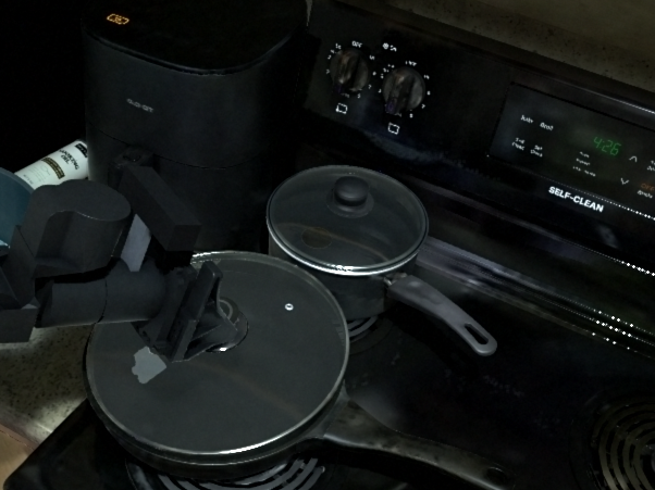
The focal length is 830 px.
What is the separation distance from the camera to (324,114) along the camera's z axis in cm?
106.9

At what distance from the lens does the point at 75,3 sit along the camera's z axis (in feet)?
3.855

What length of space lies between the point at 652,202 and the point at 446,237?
0.274 meters

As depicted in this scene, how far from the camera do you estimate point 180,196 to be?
1.079 metres

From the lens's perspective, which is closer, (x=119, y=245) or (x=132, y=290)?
(x=132, y=290)

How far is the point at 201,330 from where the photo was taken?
0.764m

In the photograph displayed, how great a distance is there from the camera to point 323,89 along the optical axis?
1.058 meters

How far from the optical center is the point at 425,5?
1083 millimetres

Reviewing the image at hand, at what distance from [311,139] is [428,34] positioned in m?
0.232

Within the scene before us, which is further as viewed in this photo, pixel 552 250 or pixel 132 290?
pixel 552 250

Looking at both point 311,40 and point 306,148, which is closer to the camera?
point 311,40

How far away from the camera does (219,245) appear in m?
1.126

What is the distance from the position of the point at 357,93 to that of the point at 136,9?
0.967ft

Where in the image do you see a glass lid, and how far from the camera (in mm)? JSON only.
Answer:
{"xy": [335, 221], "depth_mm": 967}

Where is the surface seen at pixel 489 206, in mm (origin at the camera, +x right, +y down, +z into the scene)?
(205, -48, 1058)

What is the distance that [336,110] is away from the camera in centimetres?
106.0

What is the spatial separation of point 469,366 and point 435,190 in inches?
9.26

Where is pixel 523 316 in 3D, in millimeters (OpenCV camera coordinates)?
(251, 92, 1061)
